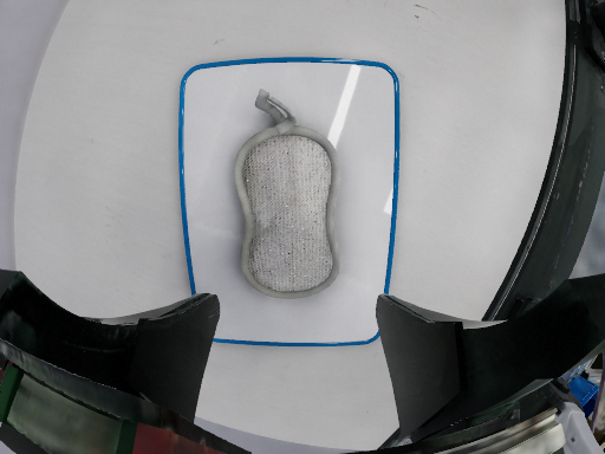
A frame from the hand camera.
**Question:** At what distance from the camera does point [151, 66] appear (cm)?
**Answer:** Point [151, 66] sits about 22.1 centimetres away.

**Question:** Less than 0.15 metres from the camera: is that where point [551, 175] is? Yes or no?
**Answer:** no

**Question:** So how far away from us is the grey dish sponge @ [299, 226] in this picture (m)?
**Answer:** Close to 0.238 metres.

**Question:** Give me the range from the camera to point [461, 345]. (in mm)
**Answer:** Roughly 60 millimetres.

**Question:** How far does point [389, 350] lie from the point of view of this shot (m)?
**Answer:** Roughly 0.115 metres.

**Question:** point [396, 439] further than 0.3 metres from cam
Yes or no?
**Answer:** yes

